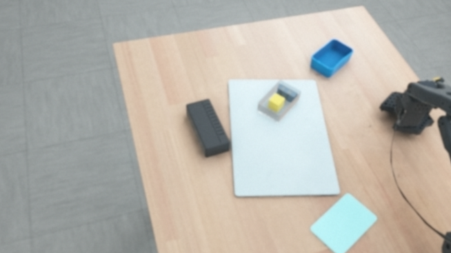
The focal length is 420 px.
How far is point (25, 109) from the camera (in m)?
1.806
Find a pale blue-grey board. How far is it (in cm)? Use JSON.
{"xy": [298, 169], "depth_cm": 81.3}
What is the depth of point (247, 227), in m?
0.740
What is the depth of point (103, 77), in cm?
194.5
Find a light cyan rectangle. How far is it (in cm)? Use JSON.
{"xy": [332, 226], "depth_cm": 75.0}
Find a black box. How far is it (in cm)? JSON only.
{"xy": [207, 137], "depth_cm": 81.1}
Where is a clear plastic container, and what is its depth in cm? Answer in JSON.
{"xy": [262, 103], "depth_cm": 89.3}
